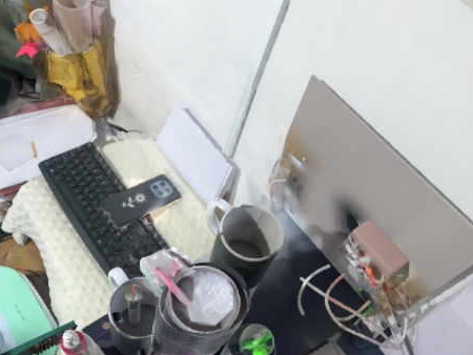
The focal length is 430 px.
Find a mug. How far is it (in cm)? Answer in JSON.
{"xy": [207, 289], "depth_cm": 49.2}
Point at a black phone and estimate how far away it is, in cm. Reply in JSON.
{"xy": [135, 207], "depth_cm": 94.6}
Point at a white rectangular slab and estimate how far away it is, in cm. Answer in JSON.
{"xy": [209, 169], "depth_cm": 94.3}
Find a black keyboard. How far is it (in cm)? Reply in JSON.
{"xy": [86, 168], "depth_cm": 99.4}
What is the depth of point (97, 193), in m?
0.965
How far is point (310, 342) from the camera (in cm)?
68.3
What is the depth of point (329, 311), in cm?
56.6
